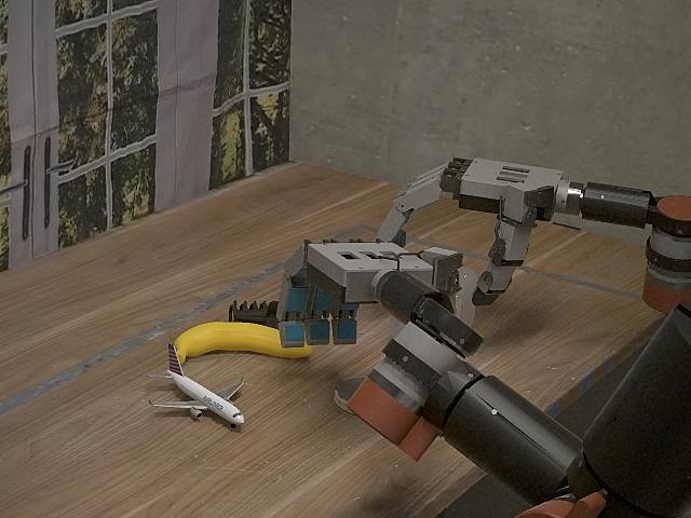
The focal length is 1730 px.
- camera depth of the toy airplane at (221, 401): 1.88 m
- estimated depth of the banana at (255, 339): 2.06 m
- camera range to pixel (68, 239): 2.38 m
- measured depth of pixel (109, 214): 2.45 m
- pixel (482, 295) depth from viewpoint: 2.09 m
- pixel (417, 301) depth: 1.68 m
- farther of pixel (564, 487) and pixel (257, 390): pixel (257, 390)
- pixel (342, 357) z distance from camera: 2.08 m
